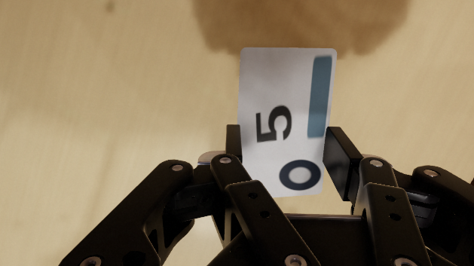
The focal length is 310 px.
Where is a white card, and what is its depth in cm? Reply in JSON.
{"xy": [295, 92], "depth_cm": 16.0}
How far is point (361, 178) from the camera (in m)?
0.116
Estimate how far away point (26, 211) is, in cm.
25.3
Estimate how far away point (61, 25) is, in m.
0.220
